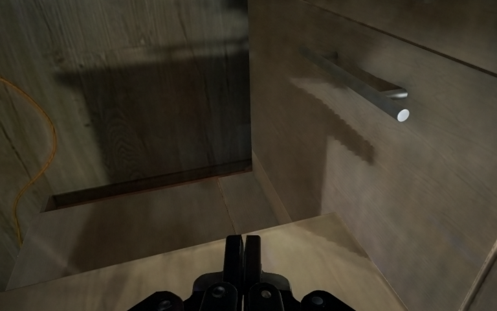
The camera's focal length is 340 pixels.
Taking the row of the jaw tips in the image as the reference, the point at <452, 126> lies above it.
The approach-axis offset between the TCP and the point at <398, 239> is 15.6 centimetres.
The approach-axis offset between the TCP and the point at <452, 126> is 10.3 centimetres.
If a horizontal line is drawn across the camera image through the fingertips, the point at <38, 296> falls below it.
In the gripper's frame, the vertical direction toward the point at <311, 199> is down.
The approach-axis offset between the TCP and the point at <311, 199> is 36.2 centimetres.
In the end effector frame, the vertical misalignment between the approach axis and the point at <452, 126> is 4.0 centimetres up.
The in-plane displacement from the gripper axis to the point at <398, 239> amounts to 15.4 centimetres right and 8.9 centimetres down.
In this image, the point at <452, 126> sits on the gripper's right.
